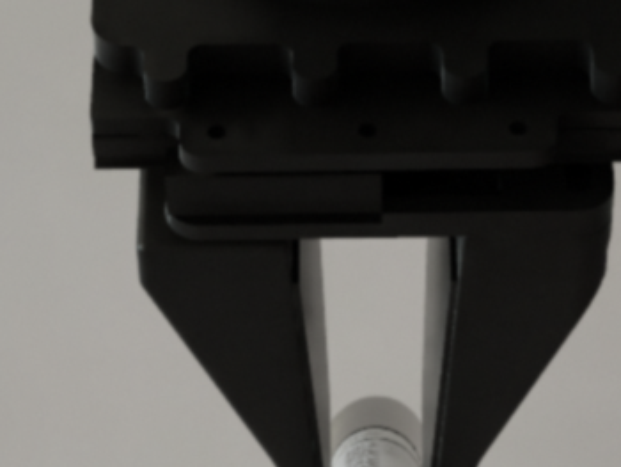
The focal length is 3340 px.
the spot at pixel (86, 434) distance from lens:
31.2 inches
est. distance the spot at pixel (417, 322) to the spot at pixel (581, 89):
14.1 inches
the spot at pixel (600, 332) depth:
31.4 inches
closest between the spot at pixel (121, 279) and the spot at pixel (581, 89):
the spot at pixel (581, 89)
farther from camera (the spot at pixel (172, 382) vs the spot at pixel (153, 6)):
the spot at pixel (172, 382)
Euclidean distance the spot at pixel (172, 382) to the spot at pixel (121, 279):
1.3 inches
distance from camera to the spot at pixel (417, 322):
31.6 inches
